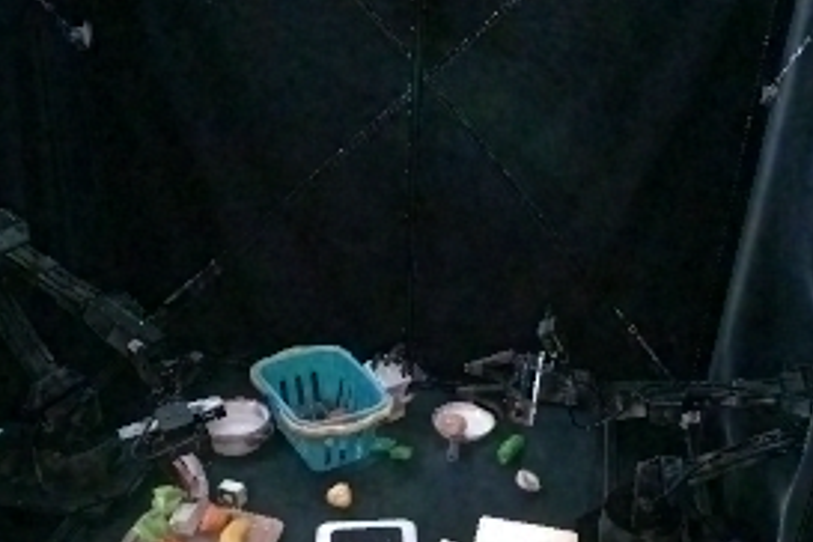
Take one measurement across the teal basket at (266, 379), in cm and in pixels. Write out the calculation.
Physical span ≈ 18.3 cm
Opposite edges: (283, 431), (363, 369)
Span in pixels = √((363 - 283)² + (431 - 369)²) = 101 px
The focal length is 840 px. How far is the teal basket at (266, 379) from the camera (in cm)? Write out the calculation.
Depth = focal length × physical span / span in pixels = 840 × 18.3 / 101 = 152.2 cm
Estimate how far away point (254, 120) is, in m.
1.545
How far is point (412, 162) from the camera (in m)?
1.534
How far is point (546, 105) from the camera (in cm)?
148.0
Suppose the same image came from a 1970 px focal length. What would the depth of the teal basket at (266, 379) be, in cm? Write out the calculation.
Depth = focal length × physical span / span in pixels = 1970 × 18.3 / 101 = 356.9 cm
